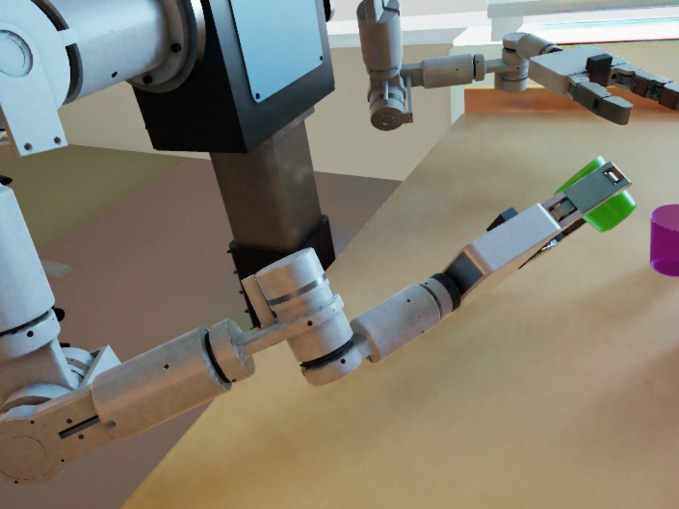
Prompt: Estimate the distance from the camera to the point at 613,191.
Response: 62.5 cm

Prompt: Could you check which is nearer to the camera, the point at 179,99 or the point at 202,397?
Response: the point at 202,397

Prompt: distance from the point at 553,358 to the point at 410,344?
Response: 17.8 cm

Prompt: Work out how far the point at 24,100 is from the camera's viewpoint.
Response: 41.2 cm

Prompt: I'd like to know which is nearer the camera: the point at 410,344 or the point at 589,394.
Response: the point at 589,394

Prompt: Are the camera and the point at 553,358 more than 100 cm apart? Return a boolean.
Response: false

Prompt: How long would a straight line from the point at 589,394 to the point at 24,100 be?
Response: 63.0 cm

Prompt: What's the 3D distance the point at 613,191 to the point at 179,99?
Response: 55.6 cm

